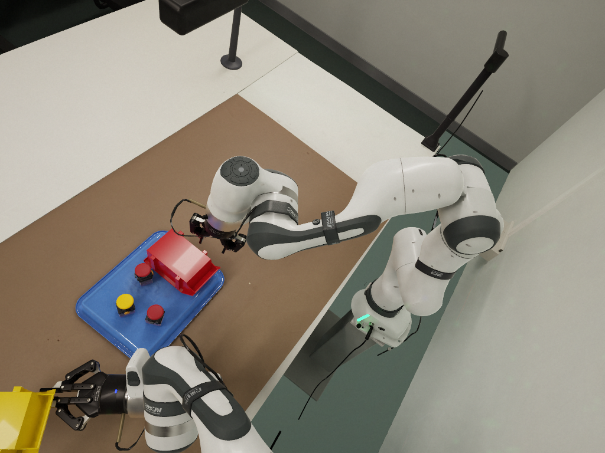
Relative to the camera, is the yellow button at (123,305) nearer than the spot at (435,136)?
Yes

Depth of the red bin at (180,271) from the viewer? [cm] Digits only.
103

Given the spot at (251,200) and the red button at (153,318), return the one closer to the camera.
spot at (251,200)

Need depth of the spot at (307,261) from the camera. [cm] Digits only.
127

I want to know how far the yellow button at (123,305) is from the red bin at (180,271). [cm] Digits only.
16

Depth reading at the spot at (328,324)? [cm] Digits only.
196

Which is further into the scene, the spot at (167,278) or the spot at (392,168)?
spot at (167,278)

